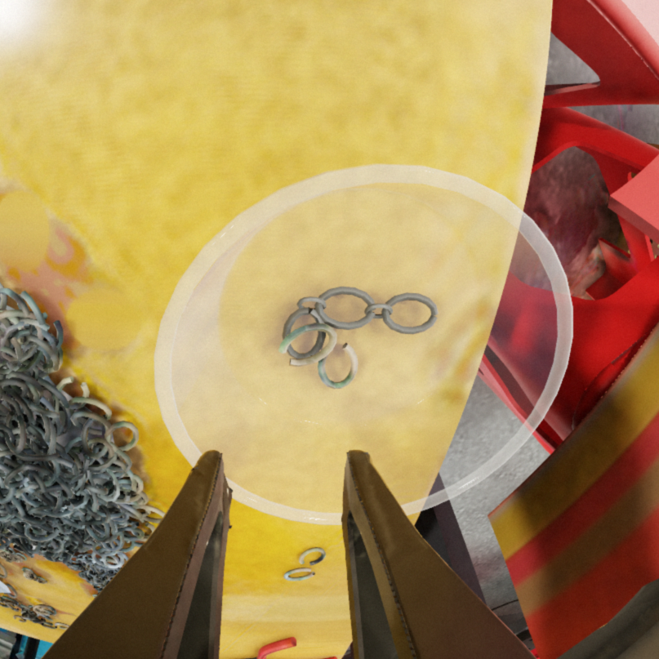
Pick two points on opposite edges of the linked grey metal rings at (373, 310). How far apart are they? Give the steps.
Physical size ≈ 4.9 cm
Endpoints: (289, 314), (436, 308)
Size in pixels = sqrt((436 - 289)^2 + (314 - 308)^2) = 147 px
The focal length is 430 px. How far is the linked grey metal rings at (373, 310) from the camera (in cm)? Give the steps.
Distance from the camera = focal length * physical size / size in pixels = 430 * 4.9 / 147 = 14.3 cm
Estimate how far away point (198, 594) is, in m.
0.081
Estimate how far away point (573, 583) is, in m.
0.183
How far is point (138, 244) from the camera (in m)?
0.129
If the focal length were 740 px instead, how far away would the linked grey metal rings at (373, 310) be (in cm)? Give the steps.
Distance from the camera = focal length * physical size / size in pixels = 740 * 4.9 / 147 = 24.7 cm
